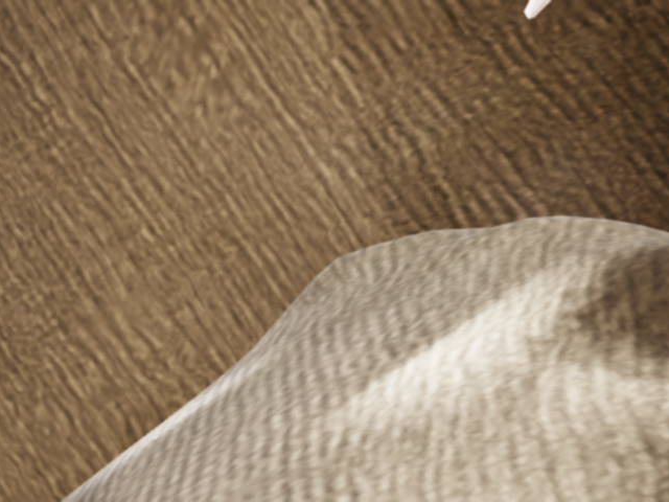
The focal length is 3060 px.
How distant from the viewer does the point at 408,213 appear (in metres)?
0.671

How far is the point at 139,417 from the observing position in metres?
0.692

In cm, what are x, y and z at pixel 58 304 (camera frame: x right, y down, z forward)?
(-6.3, 1.2, 70.0)

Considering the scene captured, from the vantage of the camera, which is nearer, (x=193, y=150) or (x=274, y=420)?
(x=274, y=420)

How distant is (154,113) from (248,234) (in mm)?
37

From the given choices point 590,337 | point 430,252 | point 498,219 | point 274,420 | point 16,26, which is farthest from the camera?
point 16,26

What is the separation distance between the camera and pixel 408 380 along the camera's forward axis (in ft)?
1.426

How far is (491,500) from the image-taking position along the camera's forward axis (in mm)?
376

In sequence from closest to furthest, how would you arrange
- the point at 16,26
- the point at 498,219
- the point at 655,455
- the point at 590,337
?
the point at 655,455
the point at 590,337
the point at 498,219
the point at 16,26

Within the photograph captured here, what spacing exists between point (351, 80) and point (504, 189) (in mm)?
45

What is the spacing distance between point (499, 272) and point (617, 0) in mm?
212

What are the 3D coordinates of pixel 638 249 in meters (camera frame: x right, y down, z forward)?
(0.044, 0.000, 0.446)

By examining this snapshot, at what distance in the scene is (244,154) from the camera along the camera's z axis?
692 millimetres

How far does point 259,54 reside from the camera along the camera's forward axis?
0.692m

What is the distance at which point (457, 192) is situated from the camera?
0.669 meters

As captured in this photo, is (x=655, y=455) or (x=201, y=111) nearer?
(x=655, y=455)

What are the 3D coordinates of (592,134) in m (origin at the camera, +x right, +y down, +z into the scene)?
(0.056, -0.025, 0.667)

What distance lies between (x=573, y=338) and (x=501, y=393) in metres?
0.017

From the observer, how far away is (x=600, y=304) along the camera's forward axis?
0.429 metres

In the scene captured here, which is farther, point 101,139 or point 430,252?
point 101,139

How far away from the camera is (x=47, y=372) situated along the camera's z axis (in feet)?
2.295

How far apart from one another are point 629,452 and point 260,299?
319 millimetres
